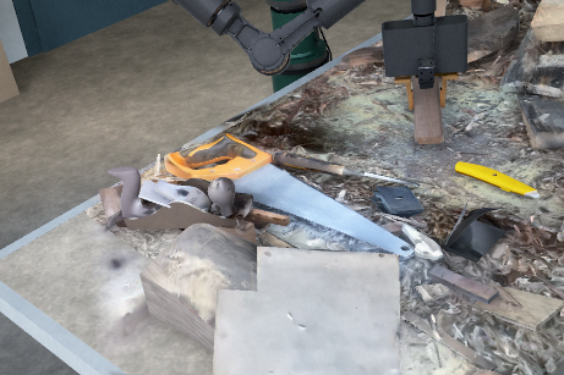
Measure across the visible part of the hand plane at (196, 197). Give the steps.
Physical size: about 22.0 cm
Opposite edges: (119, 197), (253, 197)
Size in pixels = 253 - 119 = 134 px
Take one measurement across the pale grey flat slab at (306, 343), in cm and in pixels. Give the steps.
Physical size: about 23.3 cm
Opposite edges: (214, 343), (399, 343)
Size in pixels = 399 - 214 = 185 px
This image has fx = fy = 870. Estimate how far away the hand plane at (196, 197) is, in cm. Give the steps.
Distance from the camera = focal length * physical size / size in pixels = 870 * 22.0 / 134 = 142.8 cm
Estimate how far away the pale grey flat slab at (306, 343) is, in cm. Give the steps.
Distance from the camera = focal length * physical size / size in pixels = 870 * 23.3 / 185 = 109.6 cm
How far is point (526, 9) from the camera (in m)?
1.887
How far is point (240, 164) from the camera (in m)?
1.520
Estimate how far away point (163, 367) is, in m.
1.180
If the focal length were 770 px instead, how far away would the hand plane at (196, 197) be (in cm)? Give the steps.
Distance from the camera = focal length * physical size / size in pixels = 770 * 22.0 / 134 = 126.4 cm
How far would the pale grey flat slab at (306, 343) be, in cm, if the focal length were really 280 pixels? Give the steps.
Distance from the camera = focal length * physical size / size in pixels = 280 * 23.3 / 185 = 35.3 cm
